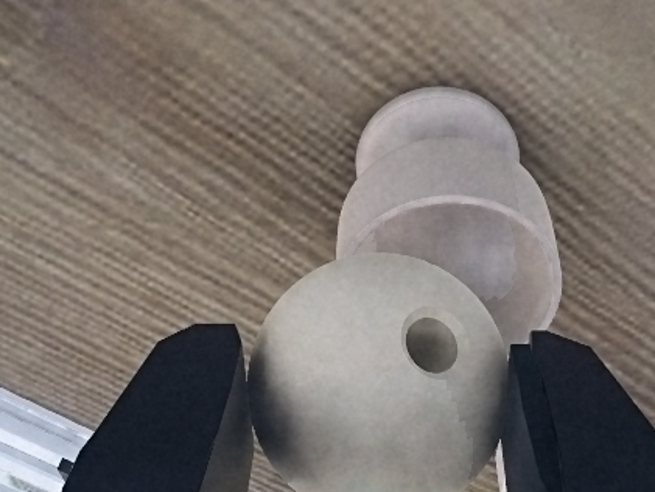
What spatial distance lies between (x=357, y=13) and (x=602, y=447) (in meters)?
0.130

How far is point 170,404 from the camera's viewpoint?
0.376ft

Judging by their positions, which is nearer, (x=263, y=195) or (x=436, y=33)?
(x=436, y=33)

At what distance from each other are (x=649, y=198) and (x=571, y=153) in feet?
0.086

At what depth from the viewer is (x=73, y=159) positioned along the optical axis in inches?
9.04

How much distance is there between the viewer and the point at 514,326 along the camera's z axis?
18.6 centimetres

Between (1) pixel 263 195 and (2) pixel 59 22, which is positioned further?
(1) pixel 263 195

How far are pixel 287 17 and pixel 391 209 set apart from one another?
0.066 m

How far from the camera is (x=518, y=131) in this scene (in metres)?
0.216

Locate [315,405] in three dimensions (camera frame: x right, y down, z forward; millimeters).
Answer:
(-2, 22, 120)

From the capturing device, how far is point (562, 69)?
0.206 meters

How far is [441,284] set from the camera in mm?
129

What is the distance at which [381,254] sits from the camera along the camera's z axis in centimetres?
13.5

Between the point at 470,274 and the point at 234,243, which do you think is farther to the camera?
the point at 234,243

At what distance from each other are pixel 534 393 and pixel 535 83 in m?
0.113

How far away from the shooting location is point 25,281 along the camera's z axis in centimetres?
25.3

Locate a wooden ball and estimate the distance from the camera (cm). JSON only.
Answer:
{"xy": [400, 369], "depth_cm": 11.8}

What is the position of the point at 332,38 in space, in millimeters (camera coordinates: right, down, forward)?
(1, -50, 206)
